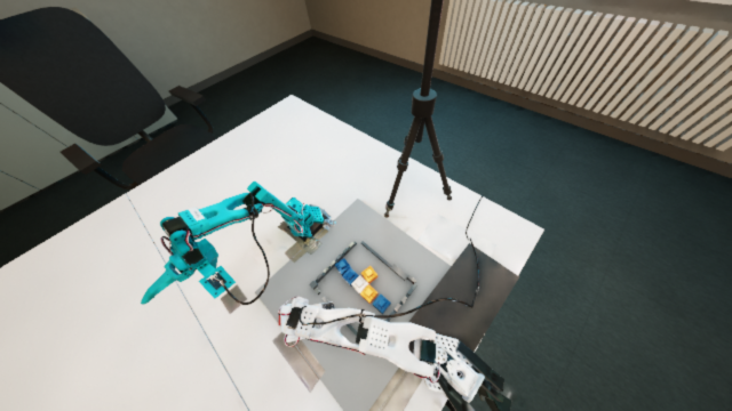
Prompt: Checking: how far is the grey baseplate @ (429, 271) from my camera right now? Roughly is fine.
Response: 60 centimeters.

Prompt: Would you say the point at (605, 308) or the point at (639, 234) is farther from the camera?
Response: The point at (639, 234).

Prompt: I want to know how far the point at (26, 407) is from the camera. Roughly is fine.
Response: 51 centimeters.

